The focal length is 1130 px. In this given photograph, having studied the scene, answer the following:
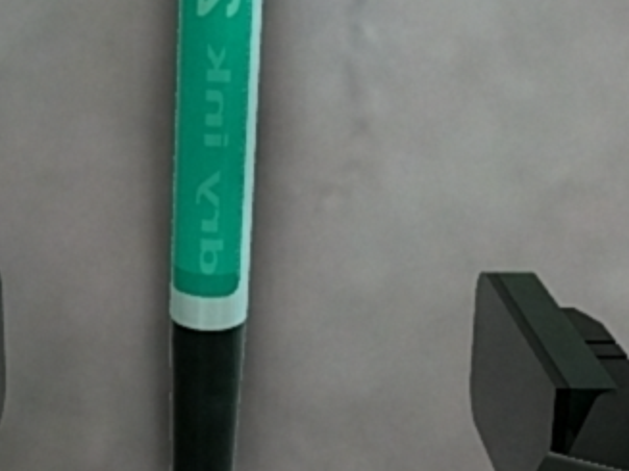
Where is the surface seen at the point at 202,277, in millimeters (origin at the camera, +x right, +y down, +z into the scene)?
(-23, 8, 232)

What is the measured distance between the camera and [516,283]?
0.15 metres

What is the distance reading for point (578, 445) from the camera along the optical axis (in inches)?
4.21

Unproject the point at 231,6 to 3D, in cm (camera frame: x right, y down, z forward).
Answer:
(-1.6, -4.4, 21.3)

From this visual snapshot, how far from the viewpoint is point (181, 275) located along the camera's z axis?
0.766 feet

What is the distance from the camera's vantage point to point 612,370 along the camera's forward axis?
0.440ft

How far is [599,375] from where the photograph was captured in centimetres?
12.3

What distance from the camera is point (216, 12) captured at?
21.3cm

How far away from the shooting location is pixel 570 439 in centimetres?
12.0

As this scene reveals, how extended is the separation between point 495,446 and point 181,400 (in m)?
0.11

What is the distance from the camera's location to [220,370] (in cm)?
24.0

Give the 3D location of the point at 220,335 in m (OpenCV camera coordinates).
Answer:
(-0.020, 0.021, 0.237)

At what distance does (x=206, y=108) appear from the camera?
22.0 centimetres
